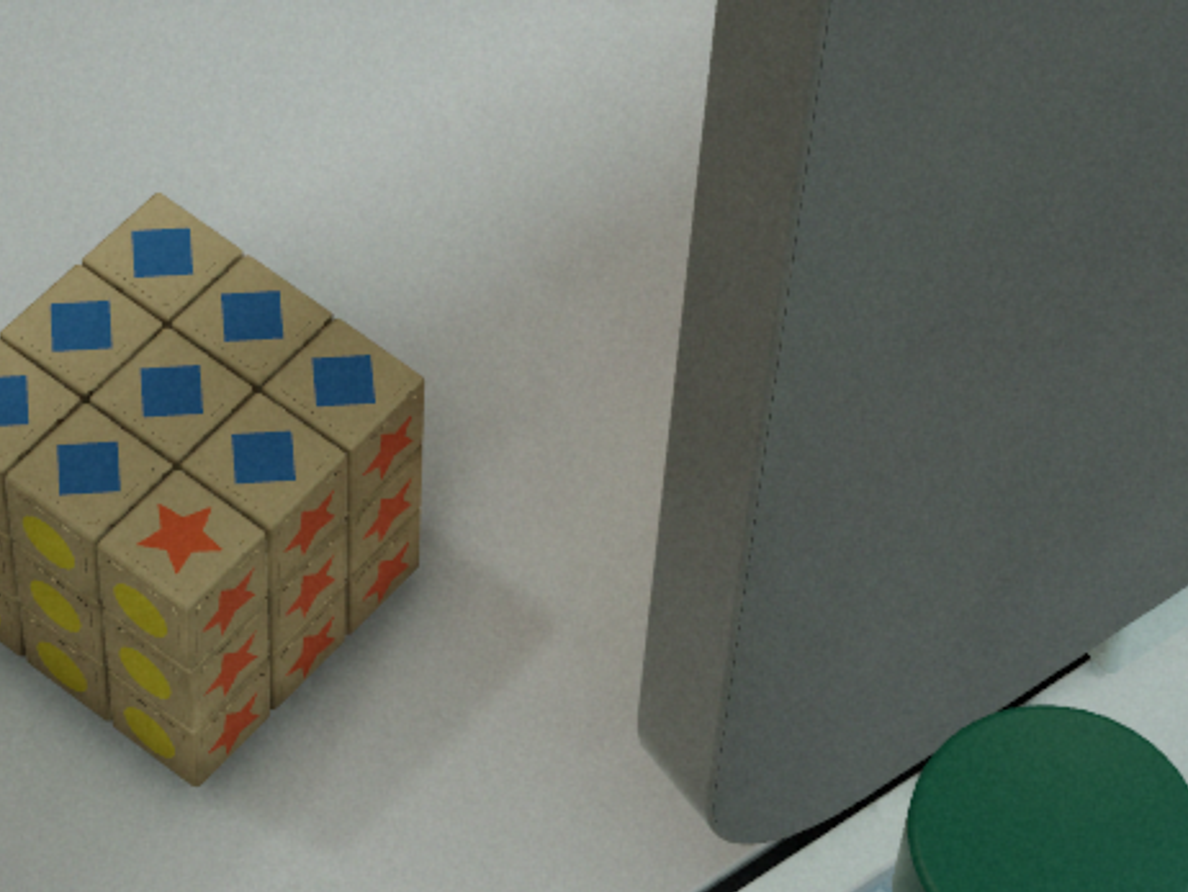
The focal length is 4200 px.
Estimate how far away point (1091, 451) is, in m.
0.616
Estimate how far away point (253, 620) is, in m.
0.650
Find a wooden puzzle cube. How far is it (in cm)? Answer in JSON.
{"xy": [273, 451], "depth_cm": 64.3}
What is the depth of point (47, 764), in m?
0.674
